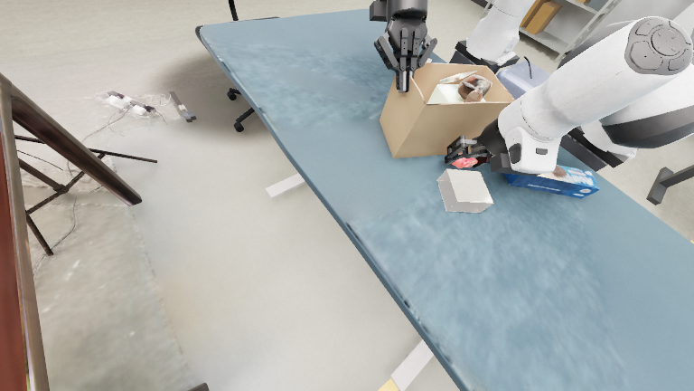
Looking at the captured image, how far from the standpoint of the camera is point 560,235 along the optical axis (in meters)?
0.510

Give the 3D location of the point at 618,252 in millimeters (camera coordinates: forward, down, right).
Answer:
(513, 126, 605)

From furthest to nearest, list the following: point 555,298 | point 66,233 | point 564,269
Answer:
1. point 66,233
2. point 564,269
3. point 555,298

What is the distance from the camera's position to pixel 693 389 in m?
0.384

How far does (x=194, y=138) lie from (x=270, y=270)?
37.35 inches

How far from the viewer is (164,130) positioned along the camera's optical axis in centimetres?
139.0

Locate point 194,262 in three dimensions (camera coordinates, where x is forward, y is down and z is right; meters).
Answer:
(1.042, 0.301, -0.689)

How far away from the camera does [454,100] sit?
508 mm

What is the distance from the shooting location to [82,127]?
1310 millimetres

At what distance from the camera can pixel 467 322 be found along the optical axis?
380 millimetres

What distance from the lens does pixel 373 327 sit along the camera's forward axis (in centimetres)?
102.6

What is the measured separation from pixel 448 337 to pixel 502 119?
0.370 m

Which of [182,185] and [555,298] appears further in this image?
[182,185]

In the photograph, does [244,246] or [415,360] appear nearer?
[415,360]

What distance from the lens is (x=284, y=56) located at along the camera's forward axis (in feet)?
2.276

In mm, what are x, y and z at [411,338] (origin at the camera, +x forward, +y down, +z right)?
(1028, 635, 288)

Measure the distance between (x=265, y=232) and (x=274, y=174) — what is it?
14.39 inches

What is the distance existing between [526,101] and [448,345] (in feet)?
1.290

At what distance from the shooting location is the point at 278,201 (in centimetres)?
127.2

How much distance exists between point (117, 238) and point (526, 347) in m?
1.485

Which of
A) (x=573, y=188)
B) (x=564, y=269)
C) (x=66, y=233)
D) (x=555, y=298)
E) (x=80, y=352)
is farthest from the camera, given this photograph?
(x=66, y=233)

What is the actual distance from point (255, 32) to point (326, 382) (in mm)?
1278

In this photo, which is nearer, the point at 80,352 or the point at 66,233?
the point at 80,352
